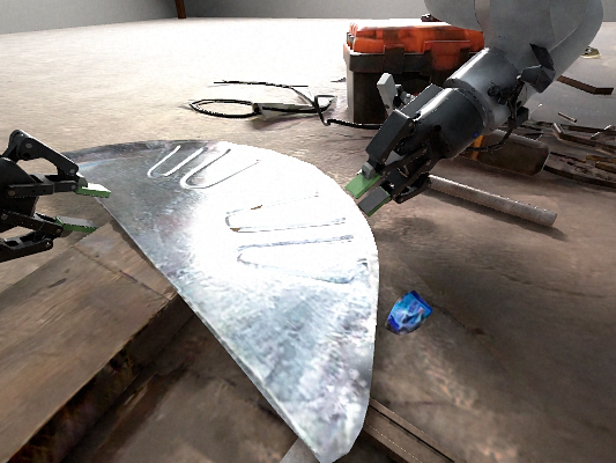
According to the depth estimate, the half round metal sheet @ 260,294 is 31.9 cm from the camera.
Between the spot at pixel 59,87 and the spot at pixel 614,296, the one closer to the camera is the spot at pixel 614,296.
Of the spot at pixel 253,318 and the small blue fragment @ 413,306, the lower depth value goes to the spot at pixel 253,318.
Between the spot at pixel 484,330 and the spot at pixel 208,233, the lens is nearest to the spot at pixel 484,330.
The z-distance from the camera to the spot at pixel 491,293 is 36.4 cm.
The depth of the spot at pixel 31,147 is 34.3 cm.
